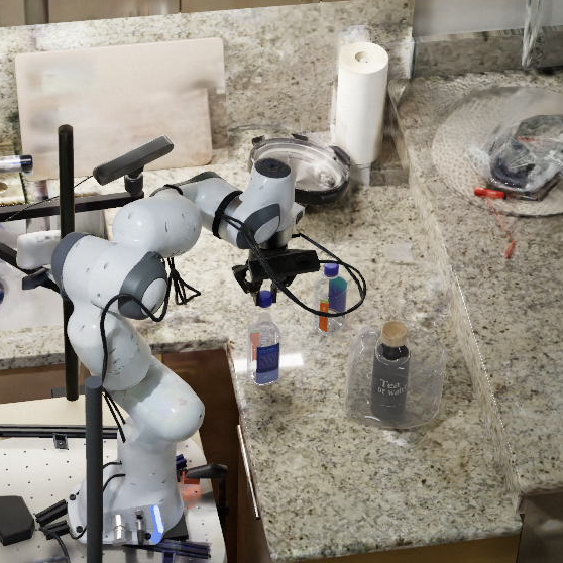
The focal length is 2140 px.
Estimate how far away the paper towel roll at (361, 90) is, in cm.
503.4
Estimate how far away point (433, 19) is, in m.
4.827
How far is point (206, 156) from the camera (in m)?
4.835
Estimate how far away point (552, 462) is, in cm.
408.7
